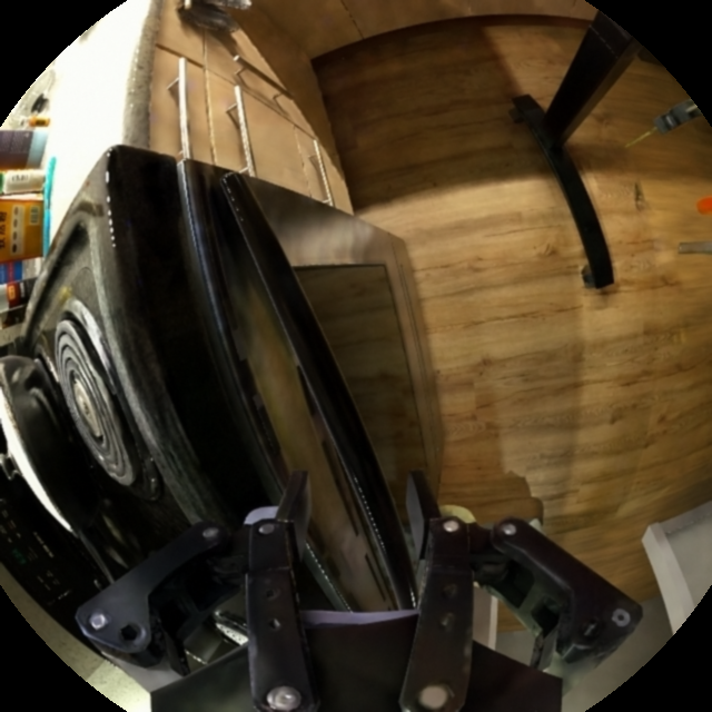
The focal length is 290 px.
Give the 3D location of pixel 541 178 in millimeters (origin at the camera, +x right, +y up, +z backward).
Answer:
(605, 580, -693)

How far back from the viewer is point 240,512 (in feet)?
0.475

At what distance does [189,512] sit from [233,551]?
92 mm

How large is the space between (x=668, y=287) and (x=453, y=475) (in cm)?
117.5

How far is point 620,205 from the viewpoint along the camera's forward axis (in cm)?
60.8

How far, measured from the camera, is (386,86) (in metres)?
0.735

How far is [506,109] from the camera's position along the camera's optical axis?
643 millimetres

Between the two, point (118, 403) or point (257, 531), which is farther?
point (118, 403)

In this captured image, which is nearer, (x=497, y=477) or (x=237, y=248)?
(x=237, y=248)

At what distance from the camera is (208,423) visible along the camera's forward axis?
13.8cm

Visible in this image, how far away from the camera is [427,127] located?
75.6cm

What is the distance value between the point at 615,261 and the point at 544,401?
57.1 centimetres

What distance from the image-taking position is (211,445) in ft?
0.449

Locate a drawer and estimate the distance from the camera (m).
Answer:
(327,185), 0.593 m

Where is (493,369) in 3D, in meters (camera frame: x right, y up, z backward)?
(0.480, -0.049, -0.941)

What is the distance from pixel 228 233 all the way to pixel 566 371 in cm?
108.3

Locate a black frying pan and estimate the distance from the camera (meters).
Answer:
(40, 411), 0.176 meters

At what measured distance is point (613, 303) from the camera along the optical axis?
72.1 centimetres
